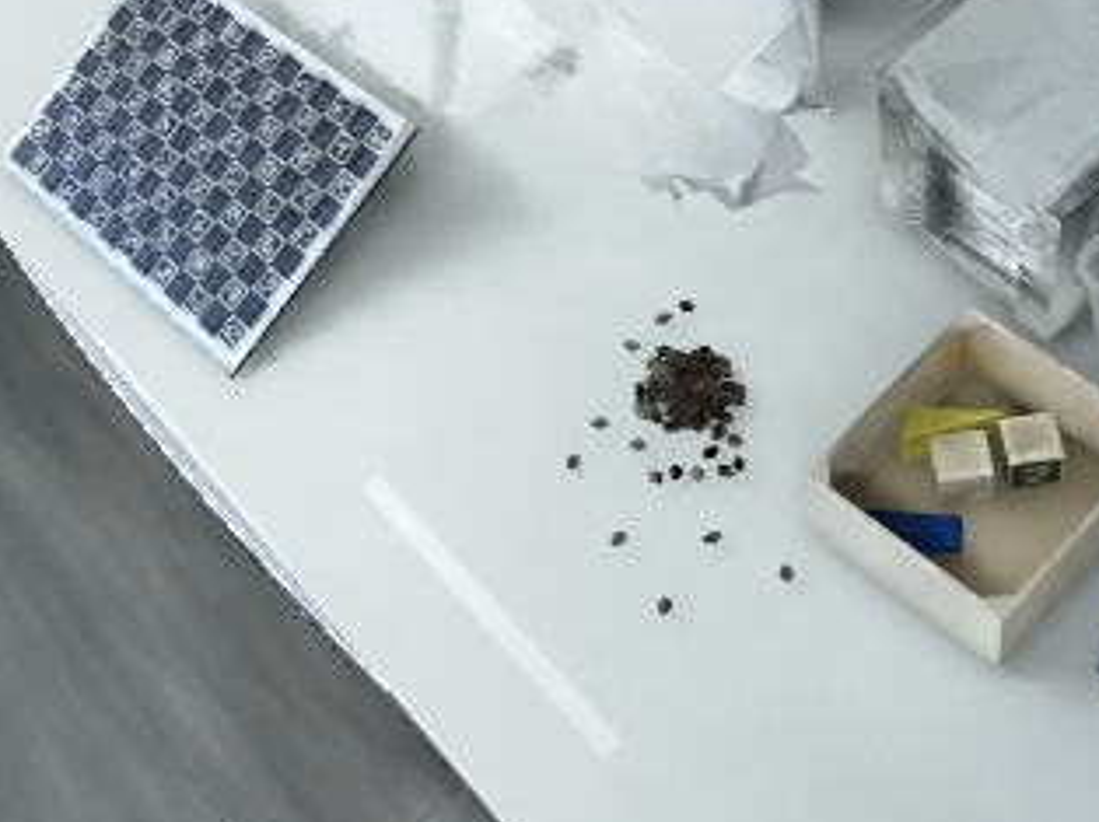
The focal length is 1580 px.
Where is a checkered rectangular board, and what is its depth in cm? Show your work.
Location: (197, 117)
Edge pixels: (112, 271), (287, 38)
Size in the image = sqrt((287 - 112)**2 + (271 - 38)**2) = 291 px
Actual size ~ 20.2 cm
Distance from the camera = focal length * actual size / size in the image = 1580 * 20.2 / 291 = 109.7 cm
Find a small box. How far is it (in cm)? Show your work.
Location: (1058, 536)
Edge pixels: (896, 594), (1069, 367)
Size in the image = sqrt((1069 - 896)**2 + (594 - 367)**2) = 285 px
Actual size ~ 15.2 cm
Distance from the camera = focal length * actual size / size in the image = 1580 * 15.2 / 285 = 84.3 cm
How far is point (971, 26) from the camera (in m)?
0.89
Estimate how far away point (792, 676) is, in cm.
85.4
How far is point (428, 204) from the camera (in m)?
1.08
